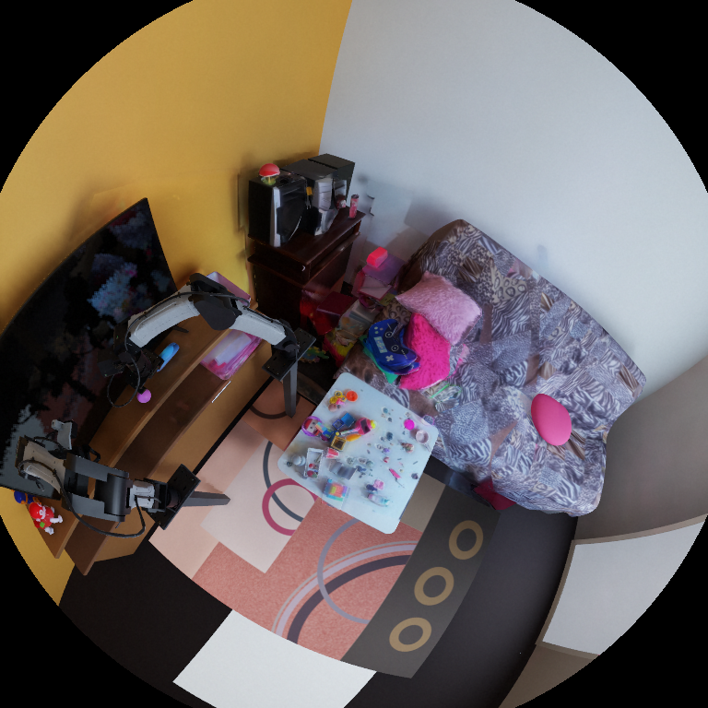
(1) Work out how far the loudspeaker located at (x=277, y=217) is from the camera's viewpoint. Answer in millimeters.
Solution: 979
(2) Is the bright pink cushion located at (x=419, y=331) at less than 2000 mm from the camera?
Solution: Yep.
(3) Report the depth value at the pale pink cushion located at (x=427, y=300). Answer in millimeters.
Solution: 1177
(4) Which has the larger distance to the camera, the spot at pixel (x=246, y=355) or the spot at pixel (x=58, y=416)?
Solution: spot at pixel (x=246, y=355)
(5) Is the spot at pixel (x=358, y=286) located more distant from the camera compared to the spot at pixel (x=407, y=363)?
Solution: Yep.
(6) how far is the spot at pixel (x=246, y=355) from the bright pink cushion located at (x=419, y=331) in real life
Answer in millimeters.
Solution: 736
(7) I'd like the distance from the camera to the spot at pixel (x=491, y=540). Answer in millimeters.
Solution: 1275
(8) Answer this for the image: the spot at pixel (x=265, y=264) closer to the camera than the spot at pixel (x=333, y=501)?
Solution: Nope.
